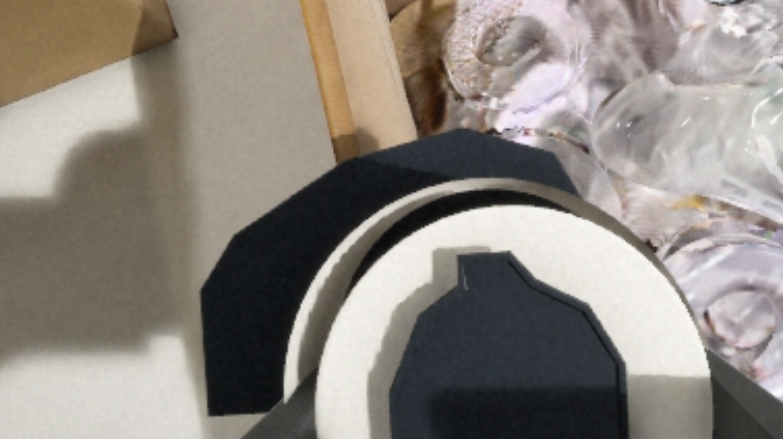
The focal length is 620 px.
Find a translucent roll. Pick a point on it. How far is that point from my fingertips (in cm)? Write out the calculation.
Where the fingertips would meet: pixel (509, 372), depth ~ 11.3 cm
Translucent roll: pixel (467, 34), depth ~ 29.2 cm
Ahead = object depth - fingertip depth = 29.2 - 11.3 = 17.9 cm
Right of the fingertips ~ -1.3 cm
Down from the fingertips ~ -9.8 cm
Total distance = sqrt(ahead**2 + right**2 + down**2) = sqrt(17.9**2 + (-1.3)**2 + (-9.8)**2) = 20.4 cm
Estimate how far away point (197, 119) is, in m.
0.335
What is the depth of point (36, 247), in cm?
32.7
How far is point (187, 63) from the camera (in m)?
0.340
